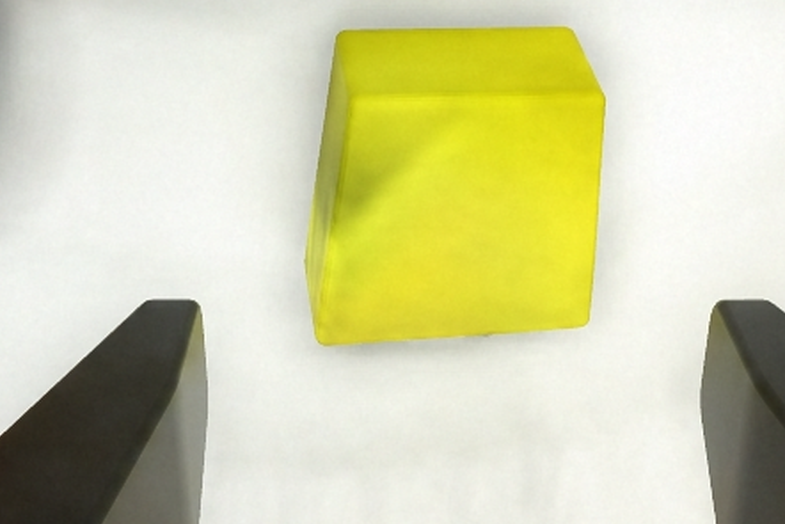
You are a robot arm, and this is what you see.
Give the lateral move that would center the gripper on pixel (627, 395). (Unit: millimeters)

18 mm to the right.

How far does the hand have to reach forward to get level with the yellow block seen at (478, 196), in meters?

0.020 m or so.

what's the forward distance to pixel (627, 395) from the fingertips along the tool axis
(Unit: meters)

0.024 m in the pointing direction.

